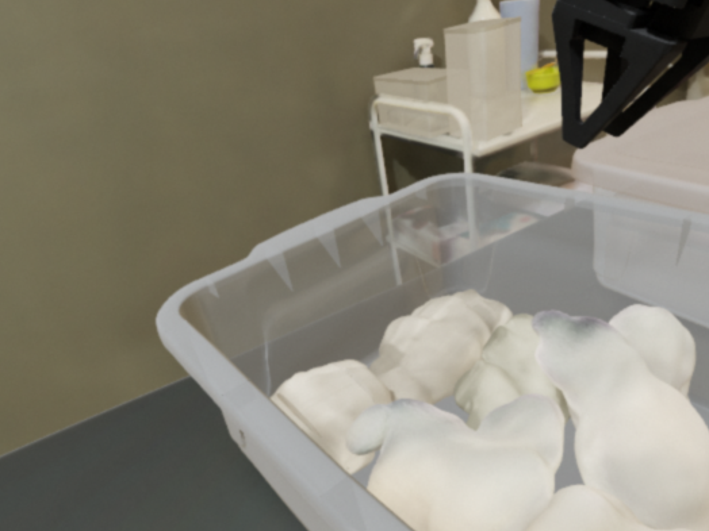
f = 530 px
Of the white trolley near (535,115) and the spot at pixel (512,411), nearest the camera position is the spot at pixel (512,411).
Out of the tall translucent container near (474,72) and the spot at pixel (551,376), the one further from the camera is the tall translucent container near (474,72).
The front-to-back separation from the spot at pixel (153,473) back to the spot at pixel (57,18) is 55.7 cm.
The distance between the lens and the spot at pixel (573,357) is 26.6 cm.
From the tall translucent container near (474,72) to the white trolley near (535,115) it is 22.4 cm.
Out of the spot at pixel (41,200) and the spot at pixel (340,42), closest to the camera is the spot at pixel (41,200).
